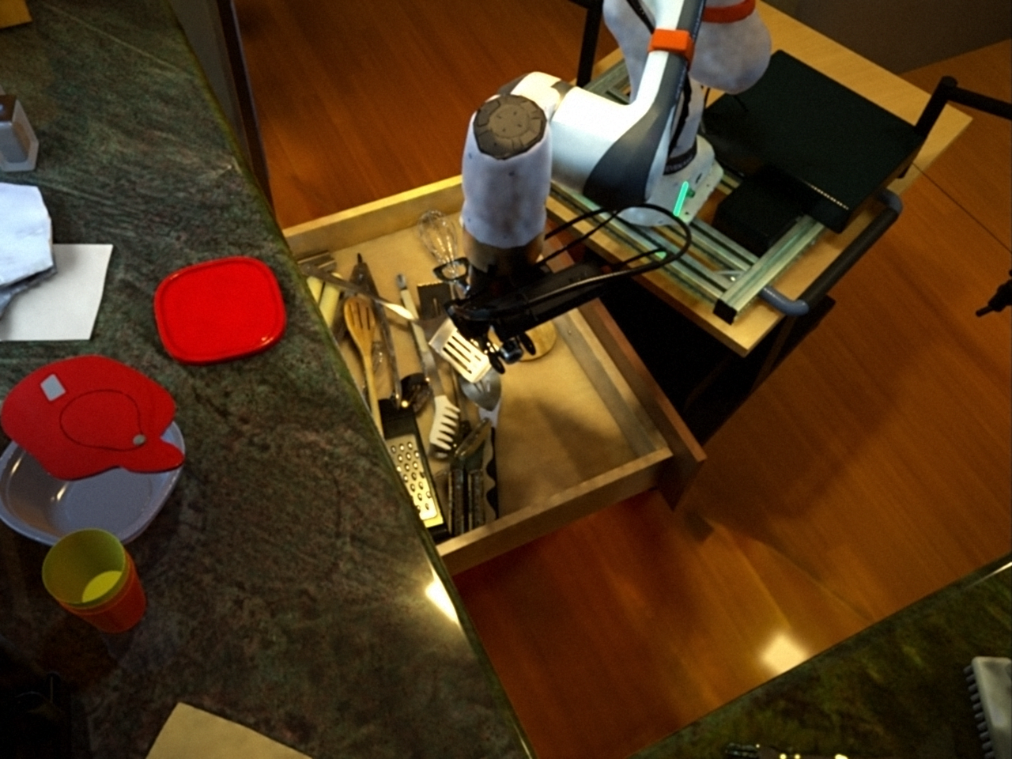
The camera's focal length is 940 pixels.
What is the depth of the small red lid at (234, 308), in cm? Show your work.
Physical span: about 16.0 cm
Edges: (158, 325), (282, 298)
Span in pixels = sqrt((282 - 158)^2 + (325 - 298)^2) = 127 px
Depth = focal length * physical span / span in pixels = 940 * 16.0 / 127 = 118.4 cm
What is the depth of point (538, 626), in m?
1.974
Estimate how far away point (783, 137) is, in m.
1.614
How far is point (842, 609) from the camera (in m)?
2.036
